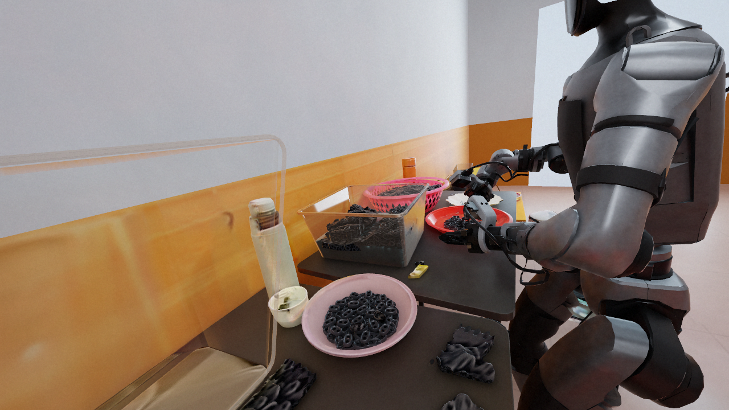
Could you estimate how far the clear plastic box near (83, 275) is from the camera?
That's 30.2cm.

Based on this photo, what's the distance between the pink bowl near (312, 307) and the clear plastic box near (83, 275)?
About 30.4cm apart.

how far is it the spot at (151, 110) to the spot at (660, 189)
That's roughly 64.4cm.

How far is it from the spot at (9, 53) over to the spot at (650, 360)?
My estimate is 88.3cm.

